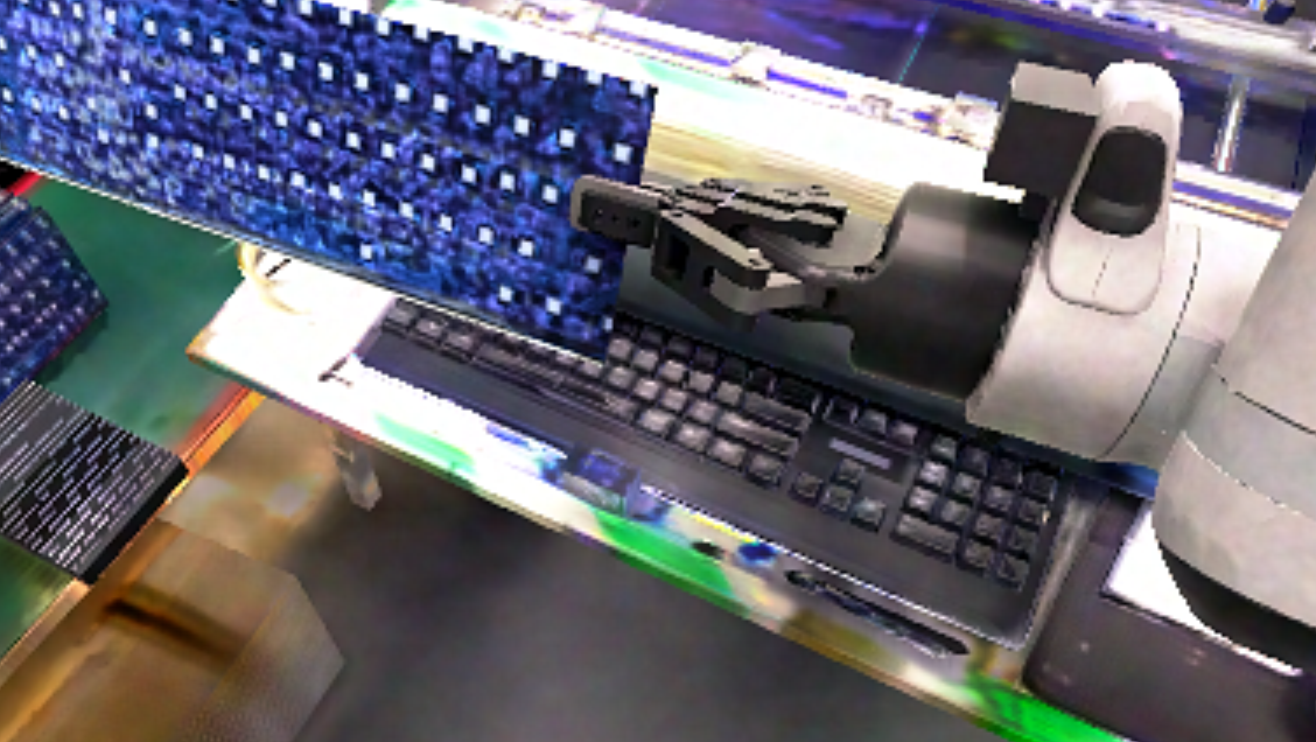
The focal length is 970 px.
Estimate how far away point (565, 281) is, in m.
0.434
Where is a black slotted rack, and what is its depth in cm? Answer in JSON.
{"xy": [64, 470], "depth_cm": 87.8}
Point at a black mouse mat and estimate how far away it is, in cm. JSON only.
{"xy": [1167, 670], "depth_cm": 52.0}
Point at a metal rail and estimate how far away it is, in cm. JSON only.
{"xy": [1286, 50], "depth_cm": 57.5}
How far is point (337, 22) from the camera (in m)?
0.422
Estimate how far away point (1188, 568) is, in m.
0.269
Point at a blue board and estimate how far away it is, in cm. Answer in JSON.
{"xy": [89, 68], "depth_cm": 49.1}
